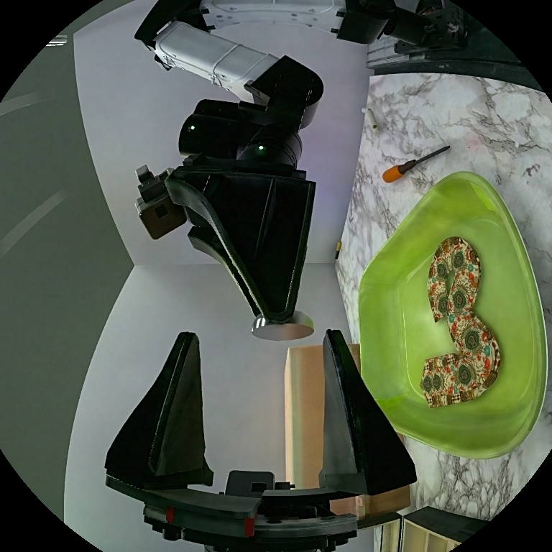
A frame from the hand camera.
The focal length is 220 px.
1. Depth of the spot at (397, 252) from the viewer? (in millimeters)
326
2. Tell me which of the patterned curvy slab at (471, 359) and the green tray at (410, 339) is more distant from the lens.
green tray
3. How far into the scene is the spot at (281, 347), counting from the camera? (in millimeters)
661
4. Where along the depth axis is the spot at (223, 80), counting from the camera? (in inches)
7.2
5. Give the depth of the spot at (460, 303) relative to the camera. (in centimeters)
22.0
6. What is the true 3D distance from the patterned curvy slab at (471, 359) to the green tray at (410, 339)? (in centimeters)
16.1
